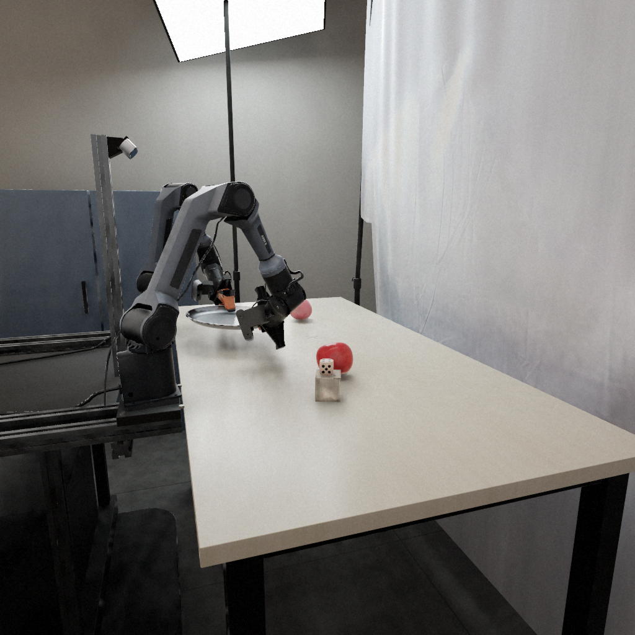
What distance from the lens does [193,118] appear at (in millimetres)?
2371

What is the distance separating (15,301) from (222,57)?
152.8 centimetres

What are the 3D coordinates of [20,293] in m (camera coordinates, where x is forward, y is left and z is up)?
(2.078, 1.313, 0.105)

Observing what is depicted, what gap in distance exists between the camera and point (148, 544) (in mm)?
1319

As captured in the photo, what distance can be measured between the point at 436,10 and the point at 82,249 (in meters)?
1.696

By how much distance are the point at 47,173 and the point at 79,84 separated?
437 millimetres

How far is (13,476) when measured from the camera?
3.430 ft

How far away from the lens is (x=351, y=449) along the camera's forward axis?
714 millimetres

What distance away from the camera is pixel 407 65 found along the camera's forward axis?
4.912ft

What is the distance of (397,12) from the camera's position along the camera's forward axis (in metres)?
1.512

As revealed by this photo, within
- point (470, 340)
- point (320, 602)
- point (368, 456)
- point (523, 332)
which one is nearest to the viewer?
point (368, 456)

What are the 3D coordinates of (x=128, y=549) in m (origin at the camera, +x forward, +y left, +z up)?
(1.297, 0.521, -0.640)

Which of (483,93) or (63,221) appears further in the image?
(63,221)

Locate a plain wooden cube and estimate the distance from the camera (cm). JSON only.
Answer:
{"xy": [329, 386], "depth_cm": 88.6}

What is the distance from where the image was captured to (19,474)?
1.053 m

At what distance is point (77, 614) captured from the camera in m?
0.915

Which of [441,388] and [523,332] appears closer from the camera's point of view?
[441,388]

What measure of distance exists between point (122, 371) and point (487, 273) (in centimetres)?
88.2
